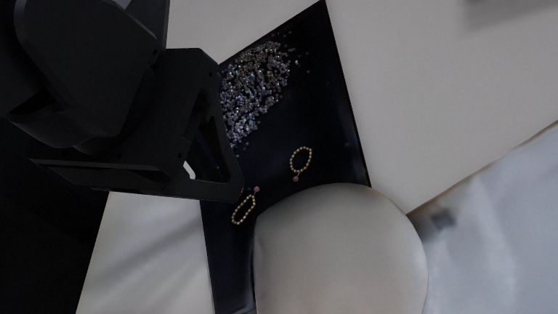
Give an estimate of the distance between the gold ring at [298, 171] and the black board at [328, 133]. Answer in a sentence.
It's about 1.1 inches.
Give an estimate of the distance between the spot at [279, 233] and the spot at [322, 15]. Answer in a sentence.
It's about 5.8 inches.
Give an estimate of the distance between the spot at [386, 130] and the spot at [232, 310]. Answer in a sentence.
It's about 5.0 inches.
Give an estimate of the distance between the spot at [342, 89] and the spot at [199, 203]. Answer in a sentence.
It's about 4.3 inches.
